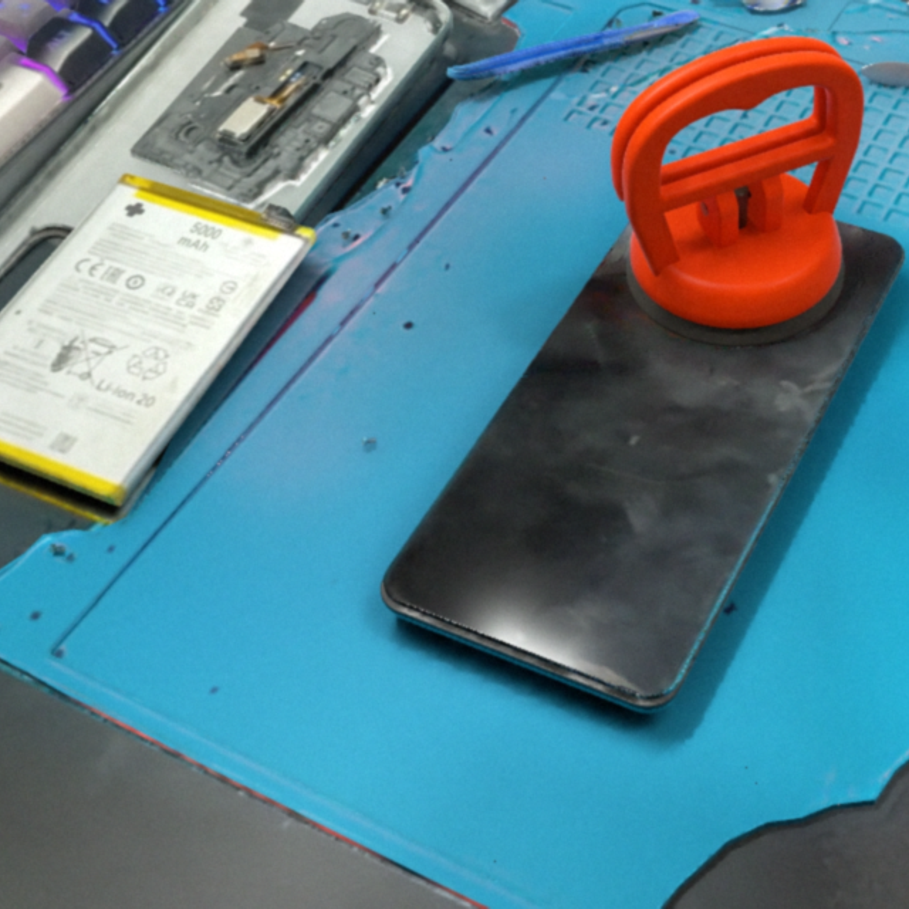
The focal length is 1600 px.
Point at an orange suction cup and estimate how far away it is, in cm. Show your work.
Pixel: (703, 237)
Opposite edges: (737, 45), (737, 346)
Size in pixels = 346 - 45 = 301 px
Actual size: about 7.6 cm
Distance = focal length * actual size / size in pixels = 1600 * 7.6 / 301 = 40.4 cm
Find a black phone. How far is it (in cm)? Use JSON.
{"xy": [483, 645], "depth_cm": 36.0}
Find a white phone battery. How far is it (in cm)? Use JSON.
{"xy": [125, 316], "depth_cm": 42.6}
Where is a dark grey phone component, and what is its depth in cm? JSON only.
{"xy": [249, 134], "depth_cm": 47.2}
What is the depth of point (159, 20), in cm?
50.0
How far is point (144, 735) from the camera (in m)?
0.358
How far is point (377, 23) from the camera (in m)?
0.503
